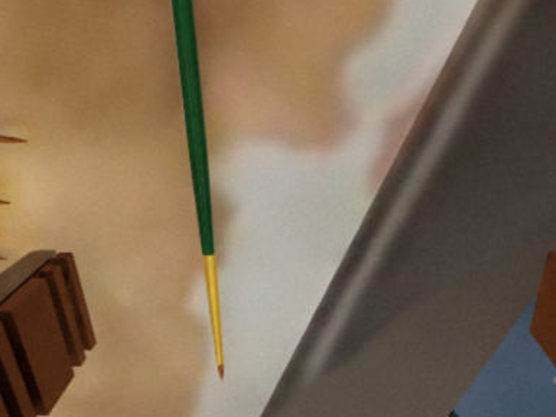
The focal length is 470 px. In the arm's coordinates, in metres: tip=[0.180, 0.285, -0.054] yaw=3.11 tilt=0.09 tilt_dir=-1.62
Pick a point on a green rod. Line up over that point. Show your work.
Green rod: at (189, 59)
Going straight down, the gripper lands at: (307, 216)
Offset right in the image ≈ -0.024 m
Offset up in the image ≈ 0.034 m
Image right, in the arm's axes = (cos(yaw), sin(yaw)) = (cos(3.11), sin(3.11)) = (-1.000, 0.032)
Image up, in the arm's axes = (-sin(yaw), cos(yaw)) = (-0.032, -1.000)
Move = offset right × image right + offset up × image up = -0.024 × (-1.000, 0.032) + 0.034 × (-0.032, -1.000) = (0.023, -0.035) m
New position = tip + move = (0.180, 0.285) + (0.023, -0.035) = (0.203, 0.250) m
Distance to move = √(0.023² + (-0.035)²) = 0.042 m
Already lined up (within 0.02 m)? 0.042 ≥ 0.02, so no
